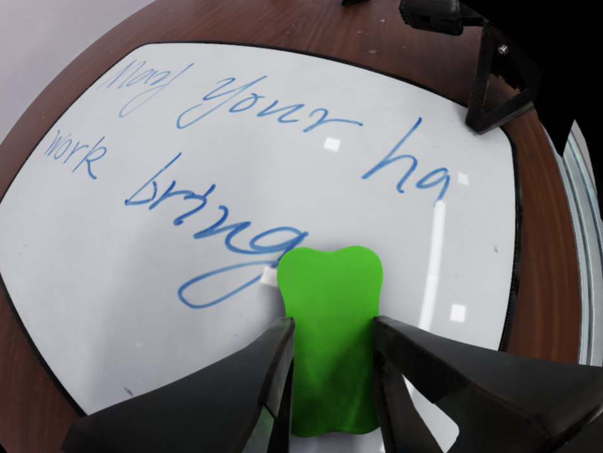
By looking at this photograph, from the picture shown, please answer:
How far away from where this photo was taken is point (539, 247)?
114mm

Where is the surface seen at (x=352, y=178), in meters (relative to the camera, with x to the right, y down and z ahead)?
(0.026, -0.024, 0.129)

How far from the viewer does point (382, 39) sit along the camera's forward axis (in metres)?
0.21

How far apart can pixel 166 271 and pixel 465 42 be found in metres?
0.39

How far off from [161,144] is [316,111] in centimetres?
10.2

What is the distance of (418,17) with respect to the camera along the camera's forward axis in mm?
151

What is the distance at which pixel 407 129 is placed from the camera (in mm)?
144

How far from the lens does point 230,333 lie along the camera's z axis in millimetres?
99

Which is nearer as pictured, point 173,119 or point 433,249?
point 433,249

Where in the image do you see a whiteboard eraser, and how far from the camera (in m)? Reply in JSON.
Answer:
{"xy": [334, 288], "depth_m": 0.090}

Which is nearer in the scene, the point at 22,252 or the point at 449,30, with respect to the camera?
the point at 22,252

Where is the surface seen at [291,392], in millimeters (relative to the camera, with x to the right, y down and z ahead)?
(-3, 51, 69)

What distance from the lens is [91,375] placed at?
86 millimetres

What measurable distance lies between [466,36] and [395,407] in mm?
407

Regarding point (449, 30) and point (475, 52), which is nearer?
point (449, 30)

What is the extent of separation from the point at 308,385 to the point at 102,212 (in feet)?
0.48

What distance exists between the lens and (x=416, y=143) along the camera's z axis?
0.14 m

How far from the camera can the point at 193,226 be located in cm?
11.9
